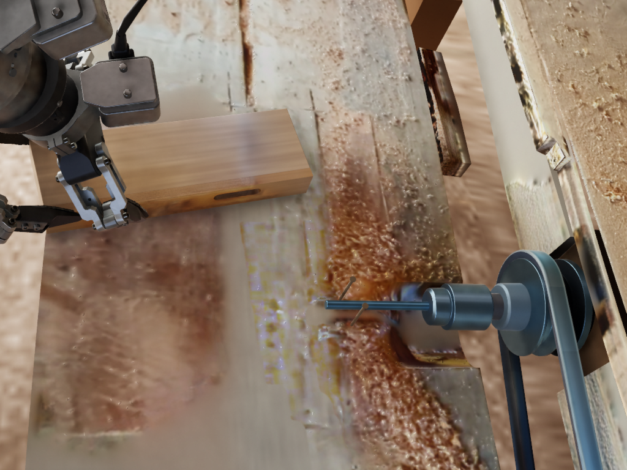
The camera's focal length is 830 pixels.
Guess how far the blue-grey pulley @ <528, 291> is from the lens. Reply in plain English.
Answer:
From where the picture was taken, the blue-grey pulley @ <528, 291> is about 75.7 centimetres away.
Guess how far the point at <585, 453> is from the lens. Reply in plain English.
Answer:
From where the picture was taken, the point at <585, 453> is about 67.3 centimetres away.
Guess how far the point at <47, 219> is from the lens. Reply in plain English.
Answer:
From where the picture was taken, the point at <47, 219> is about 66.8 centimetres away.
Guess how far the point at <33, 140> is from the lens. Reply in plain English.
Answer:
From where the picture was taken, the point at <33, 140> is about 57.8 centimetres away.
Guess how far the point at <288, 160> is from the lens. Reply in plain English.
Answer:
From where the picture was taken, the point at <288, 160> is about 77.6 centimetres away.
